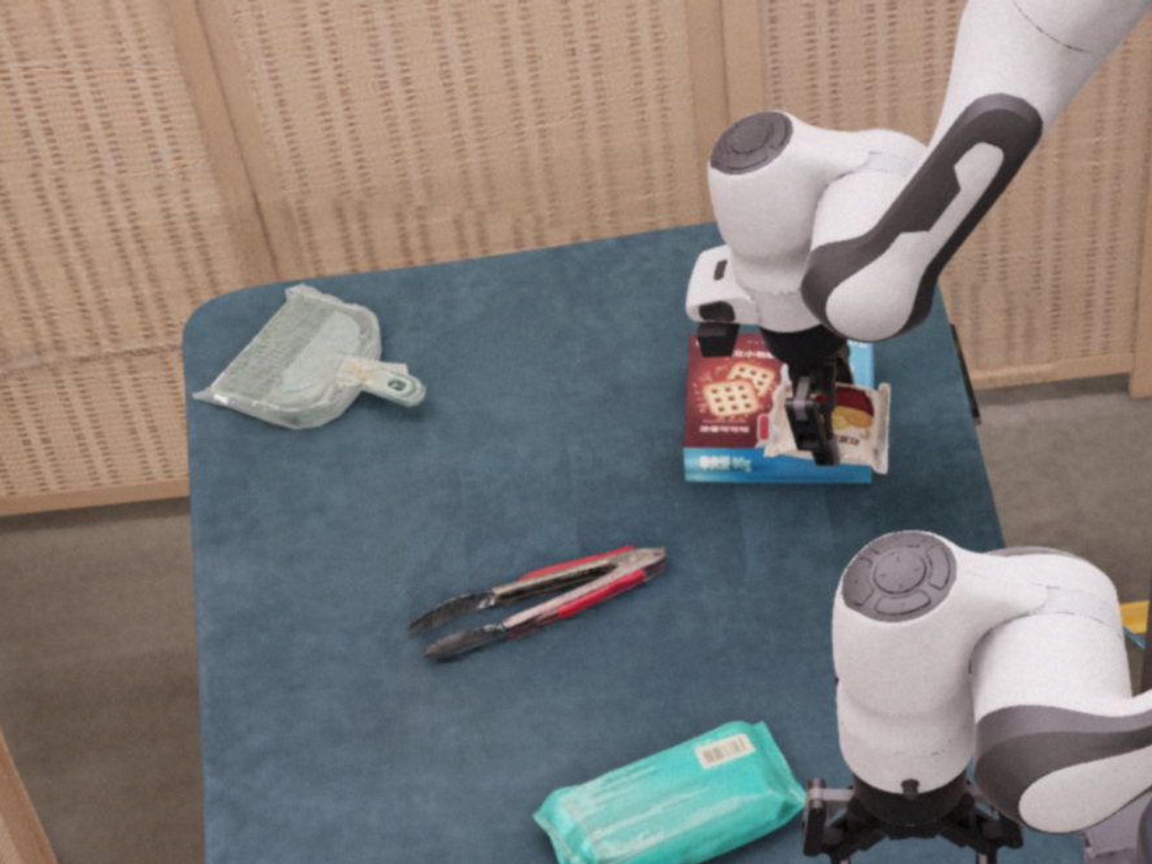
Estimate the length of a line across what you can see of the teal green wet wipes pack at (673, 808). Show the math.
Actual size ≈ 20.5 cm
Edge pixels: (557, 855), (788, 762)
Size in the image = sqrt((788 - 557)^2 + (855 - 762)^2) = 249 px
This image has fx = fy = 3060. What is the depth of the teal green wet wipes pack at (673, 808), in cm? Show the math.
Depth = focal length * actual size / size in the image = 3060 * 20.5 / 249 = 251.9 cm
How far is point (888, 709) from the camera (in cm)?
189.5
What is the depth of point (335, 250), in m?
3.393
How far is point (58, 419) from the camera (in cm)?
358.8
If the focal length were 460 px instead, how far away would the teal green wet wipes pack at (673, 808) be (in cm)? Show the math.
Depth = focal length * actual size / size in the image = 460 * 20.5 / 249 = 37.9 cm
